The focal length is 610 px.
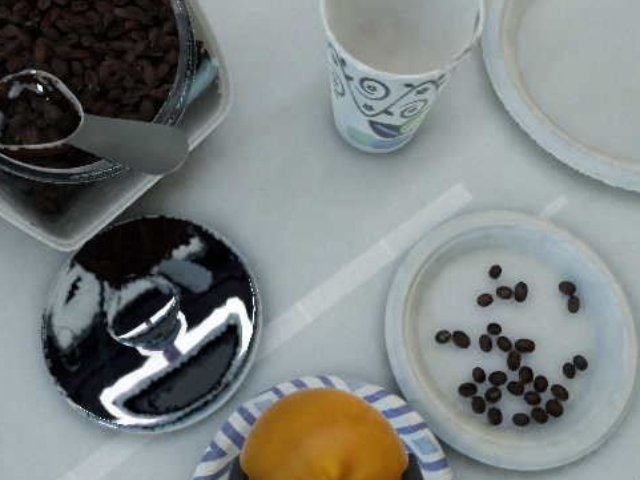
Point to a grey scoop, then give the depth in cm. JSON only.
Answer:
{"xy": [92, 133], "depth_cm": 29.1}

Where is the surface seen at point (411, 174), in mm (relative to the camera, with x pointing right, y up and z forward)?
(63, 45, 413)

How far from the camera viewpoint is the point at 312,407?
18.0 centimetres

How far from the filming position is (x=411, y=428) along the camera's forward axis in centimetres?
32.7

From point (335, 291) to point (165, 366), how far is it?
11.2 cm

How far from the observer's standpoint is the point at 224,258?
1.218ft

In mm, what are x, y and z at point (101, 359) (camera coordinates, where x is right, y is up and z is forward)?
(-125, -68, 349)

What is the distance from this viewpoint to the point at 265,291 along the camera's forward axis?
0.385 meters

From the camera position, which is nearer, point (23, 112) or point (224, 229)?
point (23, 112)

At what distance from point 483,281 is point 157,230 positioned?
20.8cm

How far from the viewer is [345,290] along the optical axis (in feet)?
1.269

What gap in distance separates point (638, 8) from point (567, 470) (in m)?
0.342

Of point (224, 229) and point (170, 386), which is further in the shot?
point (224, 229)

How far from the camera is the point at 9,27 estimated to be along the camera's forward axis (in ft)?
1.004

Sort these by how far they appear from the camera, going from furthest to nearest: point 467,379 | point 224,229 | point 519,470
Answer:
1. point 224,229
2. point 467,379
3. point 519,470

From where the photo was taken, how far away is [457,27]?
1.143 feet

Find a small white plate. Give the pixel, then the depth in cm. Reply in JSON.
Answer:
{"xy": [454, 275], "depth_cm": 39.0}

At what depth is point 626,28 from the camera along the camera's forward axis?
45.4 centimetres

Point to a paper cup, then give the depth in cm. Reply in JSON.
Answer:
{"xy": [422, 29], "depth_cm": 37.8}

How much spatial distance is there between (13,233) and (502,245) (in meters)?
0.318

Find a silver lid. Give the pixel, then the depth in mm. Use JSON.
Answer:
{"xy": [178, 342], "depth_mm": 353}
